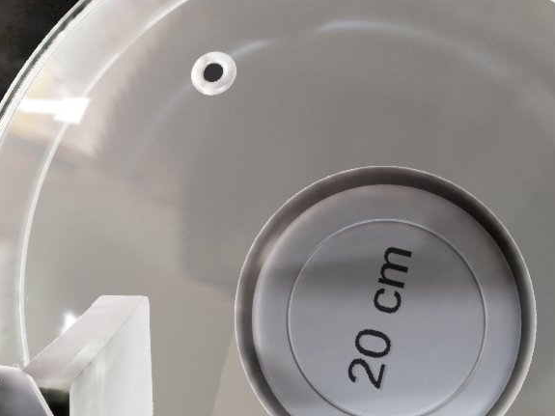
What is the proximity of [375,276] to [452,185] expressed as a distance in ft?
0.068

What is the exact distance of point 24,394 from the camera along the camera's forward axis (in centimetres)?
6.9

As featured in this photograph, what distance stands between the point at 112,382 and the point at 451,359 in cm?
5.3

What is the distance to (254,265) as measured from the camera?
0.120m

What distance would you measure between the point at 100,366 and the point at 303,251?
4.0 cm

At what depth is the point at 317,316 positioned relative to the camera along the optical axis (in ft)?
0.382

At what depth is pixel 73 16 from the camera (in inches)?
6.93

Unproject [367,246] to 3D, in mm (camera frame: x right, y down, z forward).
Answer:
(15, 6, 116)

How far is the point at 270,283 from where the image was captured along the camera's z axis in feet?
0.386

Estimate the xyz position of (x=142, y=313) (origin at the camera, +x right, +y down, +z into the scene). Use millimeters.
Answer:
(-21, 16, 111)

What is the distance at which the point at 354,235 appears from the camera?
0.381ft

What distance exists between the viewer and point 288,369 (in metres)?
0.117

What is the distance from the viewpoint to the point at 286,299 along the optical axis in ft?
0.384

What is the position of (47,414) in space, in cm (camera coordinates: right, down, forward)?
(-2.0, 1.8, 6.5)

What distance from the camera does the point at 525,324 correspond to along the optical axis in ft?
0.379
